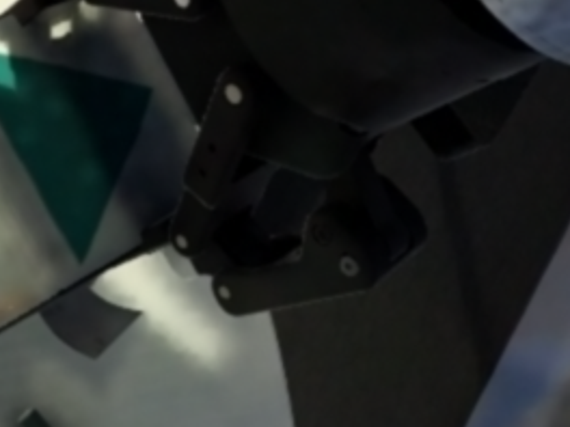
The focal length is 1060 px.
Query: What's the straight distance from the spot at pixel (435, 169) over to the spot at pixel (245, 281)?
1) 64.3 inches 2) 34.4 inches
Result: 1
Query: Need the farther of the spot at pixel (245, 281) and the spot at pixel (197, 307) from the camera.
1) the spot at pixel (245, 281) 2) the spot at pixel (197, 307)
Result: 2
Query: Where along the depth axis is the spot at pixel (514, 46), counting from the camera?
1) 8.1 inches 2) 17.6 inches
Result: 1
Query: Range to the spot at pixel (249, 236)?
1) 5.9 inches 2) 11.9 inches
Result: 2
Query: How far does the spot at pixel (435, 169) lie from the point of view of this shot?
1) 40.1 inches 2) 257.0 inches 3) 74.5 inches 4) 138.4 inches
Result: 3
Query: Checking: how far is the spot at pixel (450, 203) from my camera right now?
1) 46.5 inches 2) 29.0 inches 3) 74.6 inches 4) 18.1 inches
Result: 3
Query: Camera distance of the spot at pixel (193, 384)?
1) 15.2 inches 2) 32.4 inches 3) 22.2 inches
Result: 3
